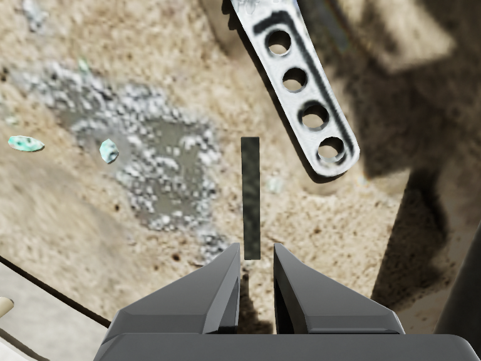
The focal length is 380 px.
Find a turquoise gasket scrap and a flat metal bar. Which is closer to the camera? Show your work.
Turquoise gasket scrap: pixel (23, 143), depth ~ 22.0 cm
Flat metal bar: pixel (272, 20), depth ~ 18.7 cm
Compare the depths: 18.7 < 22.0
Closer: flat metal bar
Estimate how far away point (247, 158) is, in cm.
22.3
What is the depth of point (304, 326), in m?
0.076
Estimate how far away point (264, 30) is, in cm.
18.9
